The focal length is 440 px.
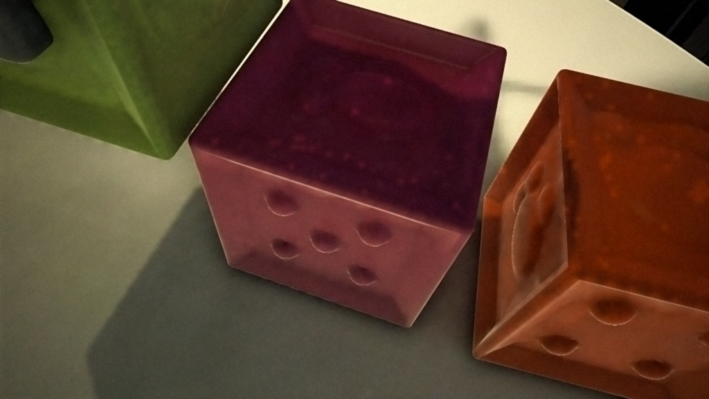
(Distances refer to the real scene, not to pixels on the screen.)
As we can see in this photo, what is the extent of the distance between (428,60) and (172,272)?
8.7 cm

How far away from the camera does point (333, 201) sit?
0.09 meters

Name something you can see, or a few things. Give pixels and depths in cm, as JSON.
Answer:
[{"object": "magenta block", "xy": [388, 134], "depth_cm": 8.8}]

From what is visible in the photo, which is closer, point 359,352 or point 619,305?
point 619,305

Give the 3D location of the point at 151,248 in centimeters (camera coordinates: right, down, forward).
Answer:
(-5.7, 1.4, 12.4)

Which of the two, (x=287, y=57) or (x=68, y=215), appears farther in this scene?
(x=68, y=215)

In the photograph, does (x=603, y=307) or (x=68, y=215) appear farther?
(x=68, y=215)

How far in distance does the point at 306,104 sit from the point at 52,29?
0.04m

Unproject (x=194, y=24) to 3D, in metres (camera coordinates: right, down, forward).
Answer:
(-0.029, -0.032, 0.079)

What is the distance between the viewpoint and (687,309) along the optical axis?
7.9 centimetres

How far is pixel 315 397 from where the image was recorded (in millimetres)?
107

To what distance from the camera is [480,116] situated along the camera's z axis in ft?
0.30

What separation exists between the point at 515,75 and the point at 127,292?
0.534 ft

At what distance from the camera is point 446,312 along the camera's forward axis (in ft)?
0.40

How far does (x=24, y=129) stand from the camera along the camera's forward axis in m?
0.14

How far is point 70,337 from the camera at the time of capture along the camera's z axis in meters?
0.11

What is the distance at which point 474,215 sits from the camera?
0.08 metres

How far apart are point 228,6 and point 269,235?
0.169 feet
